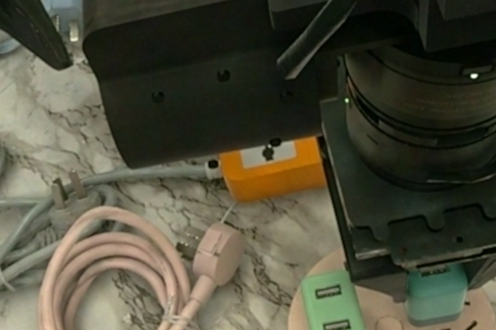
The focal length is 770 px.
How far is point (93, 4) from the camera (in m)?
0.199
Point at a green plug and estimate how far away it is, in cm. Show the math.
Location: (328, 314)
Opposite edges: (309, 329), (362, 317)
Apparent size = √((362 − 309)² + (329 − 317)²) = 54 px
Actual size ≈ 2.6 cm
Depth = focal length × actual size / apparent size = 770 × 2.6 / 54 = 37.1 cm
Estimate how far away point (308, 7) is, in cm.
18.1
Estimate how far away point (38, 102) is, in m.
0.612
